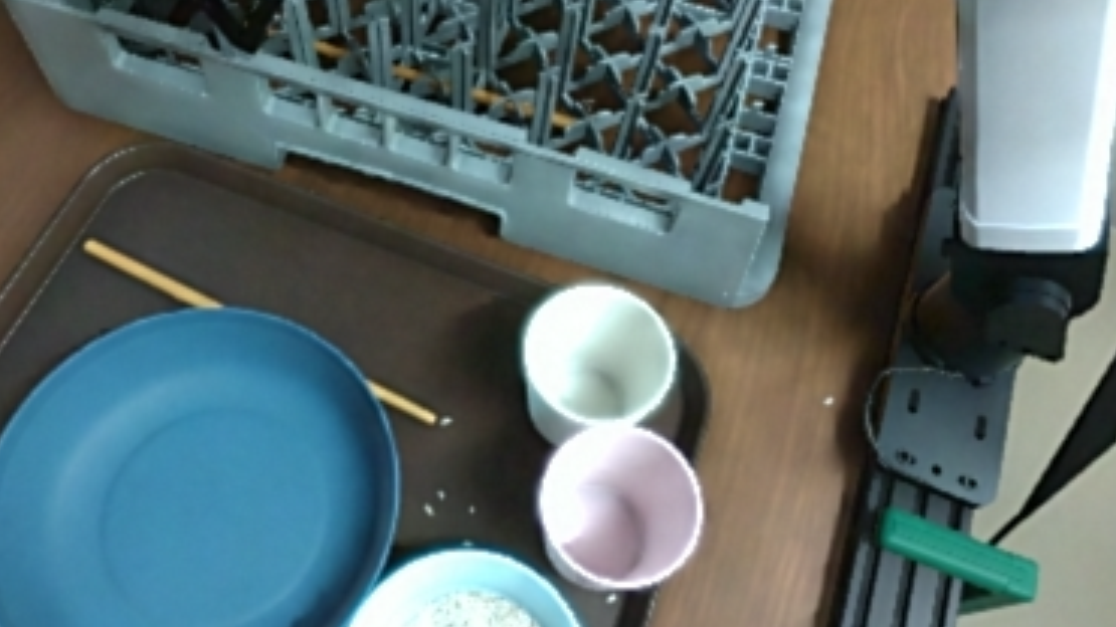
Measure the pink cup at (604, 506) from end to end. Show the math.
Real size ≈ 8.1 cm
Edge pixels: (539, 506), (699, 506)
Size in pixels = 699 - 539 = 160 px
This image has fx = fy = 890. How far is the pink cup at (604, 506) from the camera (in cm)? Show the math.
Depth = focal length * real size / size in pixels = 890 * 8.1 / 160 = 45.1 cm
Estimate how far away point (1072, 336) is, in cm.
144.8
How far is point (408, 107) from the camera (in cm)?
49.0
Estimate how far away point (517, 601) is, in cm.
46.8
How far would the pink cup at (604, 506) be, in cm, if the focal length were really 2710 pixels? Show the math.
Depth = focal length * real size / size in pixels = 2710 * 8.1 / 160 = 137.2 cm
